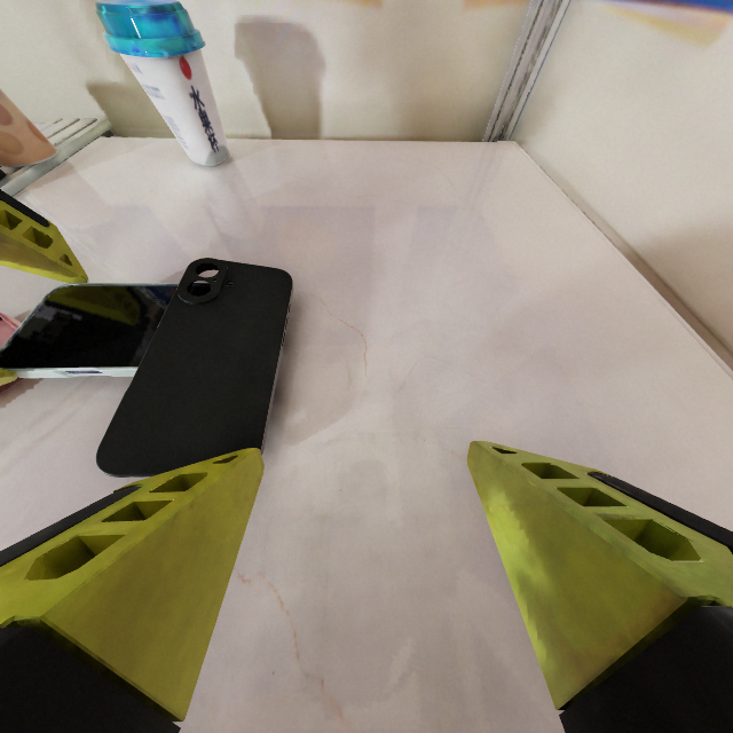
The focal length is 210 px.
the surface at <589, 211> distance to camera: 273 millimetres
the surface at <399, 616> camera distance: 99 millimetres
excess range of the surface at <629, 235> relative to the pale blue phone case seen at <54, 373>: 101 millimetres
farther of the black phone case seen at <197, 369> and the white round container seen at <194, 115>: the white round container
